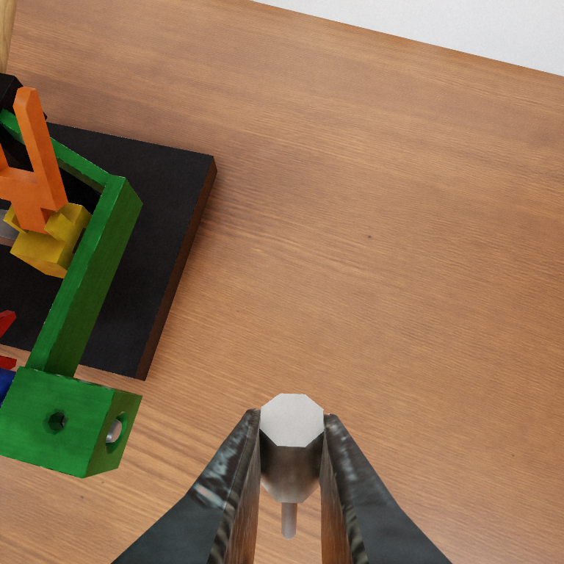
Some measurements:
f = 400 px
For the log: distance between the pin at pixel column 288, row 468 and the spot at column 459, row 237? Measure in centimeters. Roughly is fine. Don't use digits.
twenty-seven centimetres
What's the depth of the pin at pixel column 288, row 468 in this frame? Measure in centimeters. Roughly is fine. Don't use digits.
nine centimetres
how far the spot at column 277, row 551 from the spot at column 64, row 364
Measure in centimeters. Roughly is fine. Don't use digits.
eighteen centimetres
